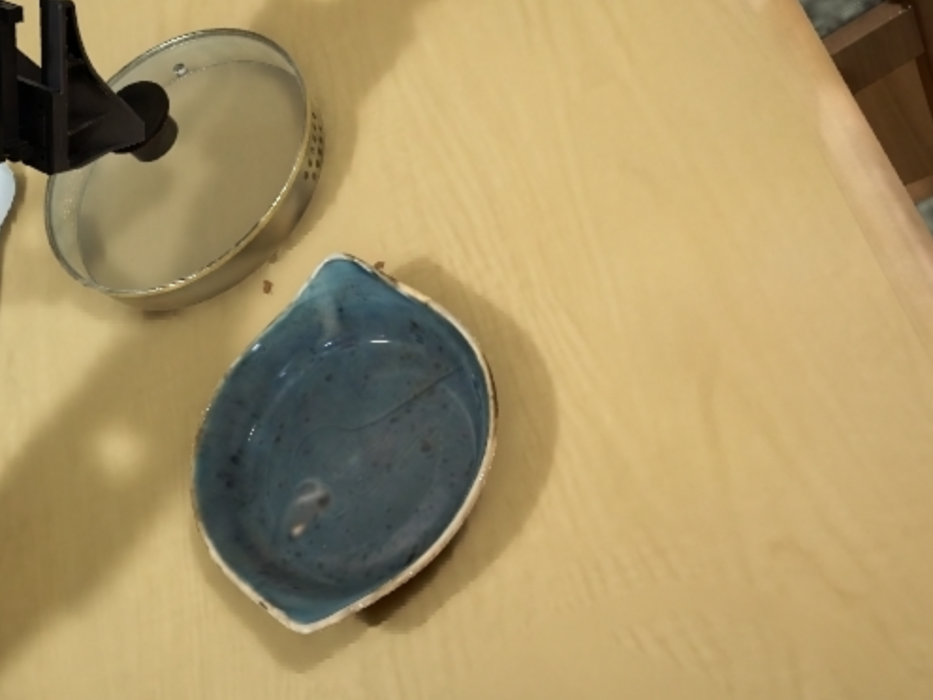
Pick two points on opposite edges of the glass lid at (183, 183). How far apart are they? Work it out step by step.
Real span ≈ 20.2 cm
Edges: (112, 298), (272, 40)
Apparent span = sqrt((272 - 112)^2 + (298 - 40)^2) = 304 px
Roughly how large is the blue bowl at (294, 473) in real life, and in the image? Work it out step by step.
Real span ≈ 18.4 cm
Edges: (229, 578), (456, 320)
Apparent span = sqrt((456 - 229)^2 + (578 - 320)^2) = 344 px
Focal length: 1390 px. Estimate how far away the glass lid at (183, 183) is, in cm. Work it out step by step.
Distance = focal length * real span / apparent span = 1390 * 20.2 / 304 = 92.4 cm
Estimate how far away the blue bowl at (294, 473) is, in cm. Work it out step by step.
Distance = focal length * real span / apparent span = 1390 * 18.4 / 344 = 74.3 cm
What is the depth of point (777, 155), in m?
0.743
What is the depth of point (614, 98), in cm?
81.2
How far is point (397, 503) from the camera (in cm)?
73.9
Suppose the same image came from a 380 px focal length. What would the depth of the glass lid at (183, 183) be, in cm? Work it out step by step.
Distance = focal length * real span / apparent span = 380 * 20.2 / 304 = 25.2 cm
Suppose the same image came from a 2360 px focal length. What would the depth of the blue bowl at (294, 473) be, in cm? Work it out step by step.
Distance = focal length * real span / apparent span = 2360 * 18.4 / 344 = 126.2 cm
